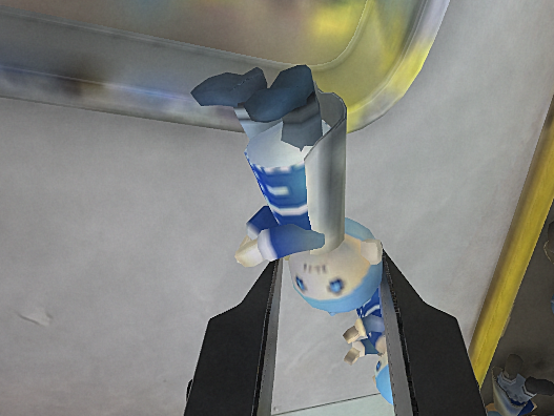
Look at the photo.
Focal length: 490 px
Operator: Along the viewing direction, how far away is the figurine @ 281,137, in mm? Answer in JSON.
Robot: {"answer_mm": 94}
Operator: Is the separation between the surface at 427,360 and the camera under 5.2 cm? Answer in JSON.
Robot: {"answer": false}
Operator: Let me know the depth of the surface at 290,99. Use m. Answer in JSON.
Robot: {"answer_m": 0.084}
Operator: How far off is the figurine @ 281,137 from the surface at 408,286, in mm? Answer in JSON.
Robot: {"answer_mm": 42}
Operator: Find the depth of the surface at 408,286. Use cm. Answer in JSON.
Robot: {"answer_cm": 10.4}
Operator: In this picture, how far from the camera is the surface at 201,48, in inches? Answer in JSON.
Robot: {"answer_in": 6.1}
